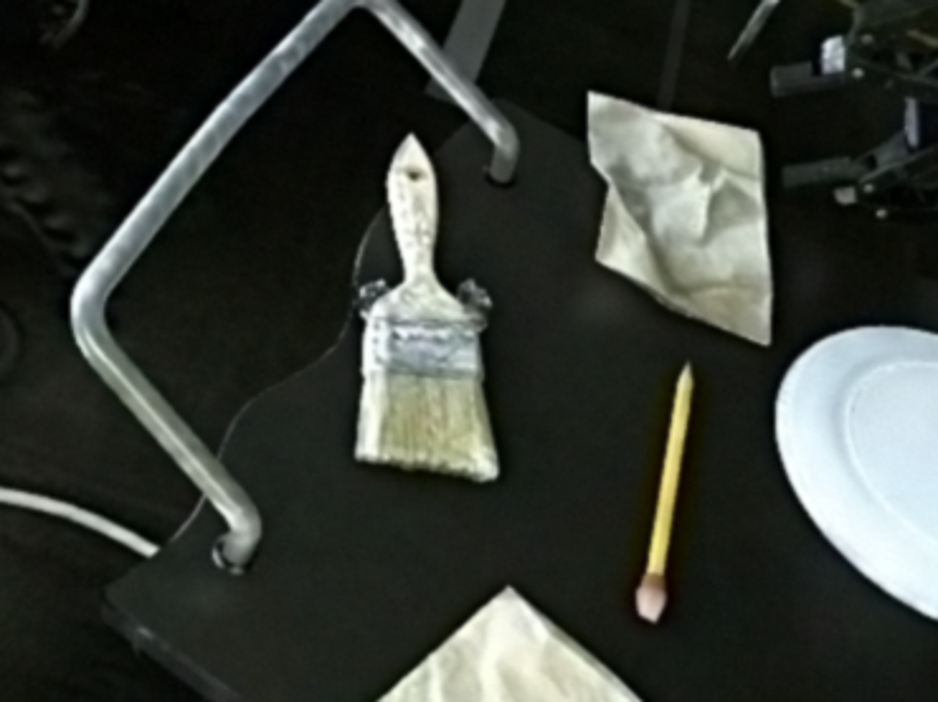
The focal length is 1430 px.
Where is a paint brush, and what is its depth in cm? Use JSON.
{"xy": [422, 394], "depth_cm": 63.8}
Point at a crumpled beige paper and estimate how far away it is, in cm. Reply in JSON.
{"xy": [657, 231], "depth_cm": 75.5}
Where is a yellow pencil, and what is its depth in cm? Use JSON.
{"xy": [650, 589], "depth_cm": 60.5}
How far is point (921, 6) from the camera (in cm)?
72.2
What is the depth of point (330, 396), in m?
0.639
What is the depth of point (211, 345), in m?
1.555
